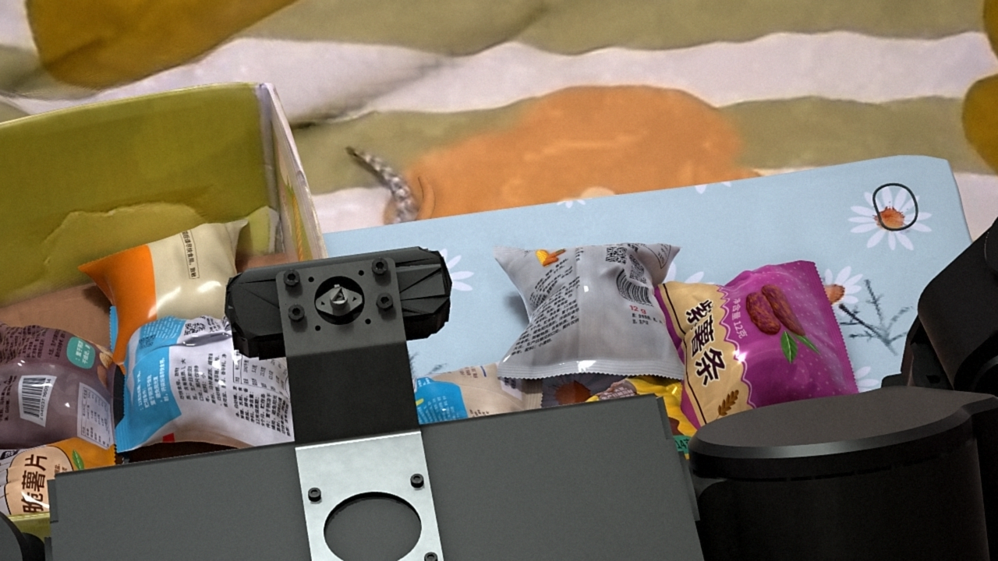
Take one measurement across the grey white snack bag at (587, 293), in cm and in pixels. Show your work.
True size: about 7.7 cm
Endpoints: (587, 245), (589, 372)
Size in the image = sqrt((589 - 587)^2 + (372 - 245)^2) = 127 px
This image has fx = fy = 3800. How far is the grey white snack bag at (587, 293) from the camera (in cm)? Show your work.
Depth = focal length * true size / size in the image = 3800 * 7.7 / 127 = 230.4 cm
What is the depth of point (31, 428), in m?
2.23
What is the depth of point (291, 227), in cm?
231.8
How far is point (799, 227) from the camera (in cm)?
239.2
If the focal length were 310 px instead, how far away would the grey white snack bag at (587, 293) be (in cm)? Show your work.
Depth = focal length * true size / size in the image = 310 * 7.7 / 127 = 18.8 cm
